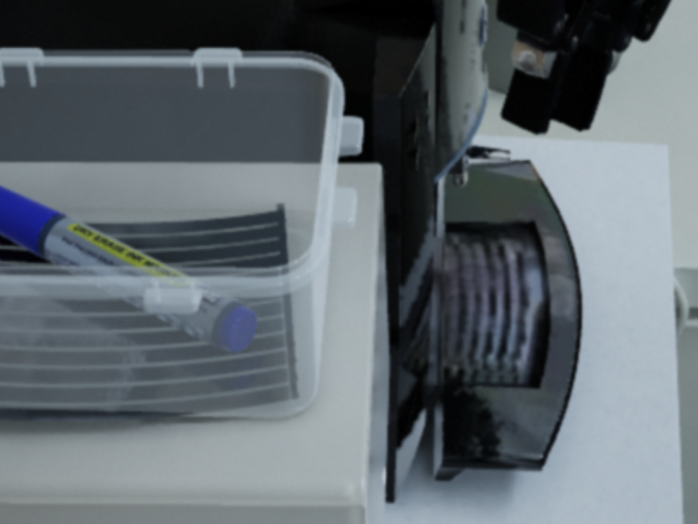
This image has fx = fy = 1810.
Operator: Tell me how far into the scene the slatted grate located at (183, 258) sits, measured from the camera.
Robot: About 69.6 centimeters.
Operator: Tell me how far into the scene the clear plastic container located at (133, 118) sits, measured from the camera.
Robot: About 68.9 centimeters.
Operator: Tell me how far into the scene pixel (514, 140) sits, measured from the camera.
Robot: About 135.5 centimeters.
Operator: Tell me how far into the scene pixel (430, 419) sits, measured from the camera.
Robot: About 115.3 centimeters.
